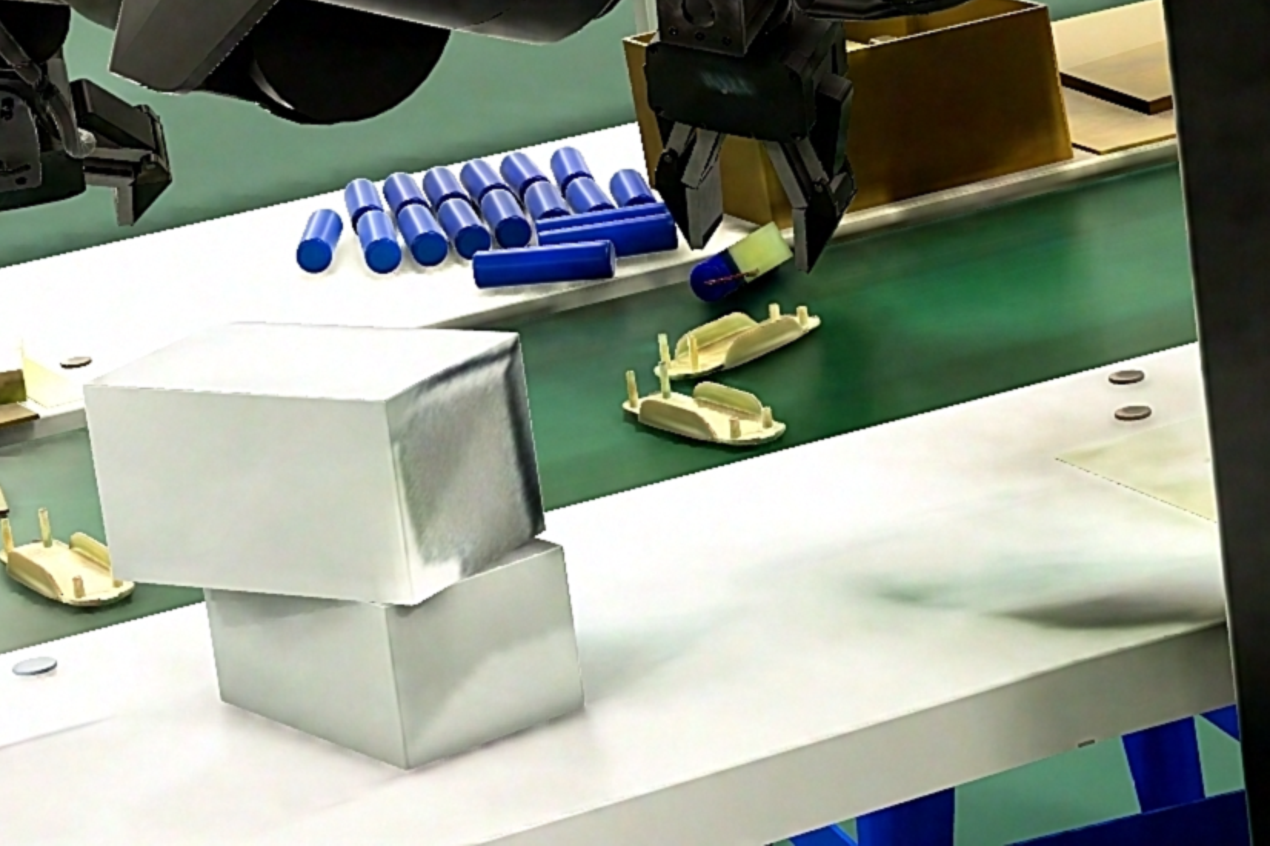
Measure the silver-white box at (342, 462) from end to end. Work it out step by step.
Real size ≈ 16.0 cm
Edge pixels: (92, 452), (537, 471)
Size in the image = √((537 - 92)² + (471 - 452)²) = 445 px
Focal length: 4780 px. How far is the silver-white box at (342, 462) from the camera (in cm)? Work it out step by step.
Distance = focal length × real size / size in the image = 4780 × 16.0 / 445 = 171.9 cm
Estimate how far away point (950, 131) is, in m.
2.39
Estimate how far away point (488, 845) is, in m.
1.59
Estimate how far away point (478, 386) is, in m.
1.68
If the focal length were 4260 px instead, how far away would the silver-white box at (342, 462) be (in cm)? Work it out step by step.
Distance = focal length × real size / size in the image = 4260 × 16.0 / 445 = 153.2 cm
